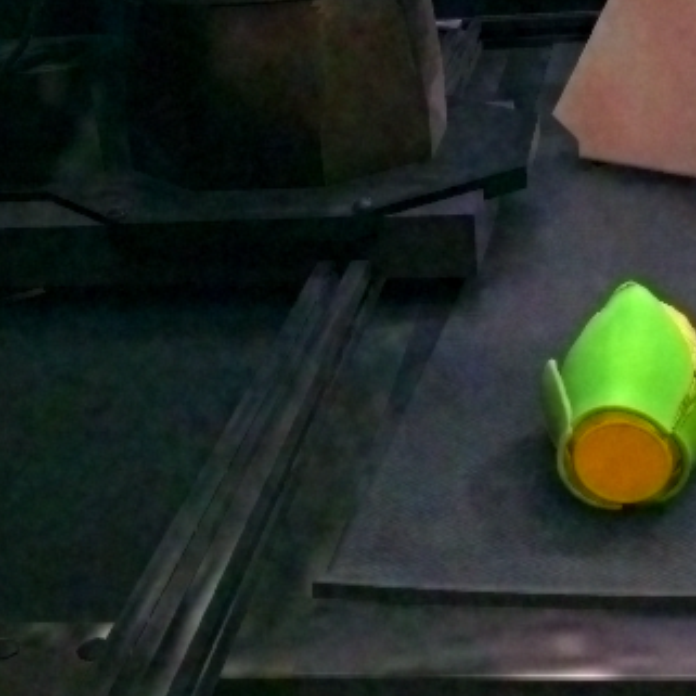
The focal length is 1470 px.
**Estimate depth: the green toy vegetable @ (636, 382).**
0.374m

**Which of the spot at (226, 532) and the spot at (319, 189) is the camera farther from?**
The spot at (319, 189)

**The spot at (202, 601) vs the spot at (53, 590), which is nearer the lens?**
The spot at (202, 601)

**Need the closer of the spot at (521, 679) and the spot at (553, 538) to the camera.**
The spot at (521, 679)

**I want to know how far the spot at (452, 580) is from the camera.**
0.364m

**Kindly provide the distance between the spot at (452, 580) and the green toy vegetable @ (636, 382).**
0.069m

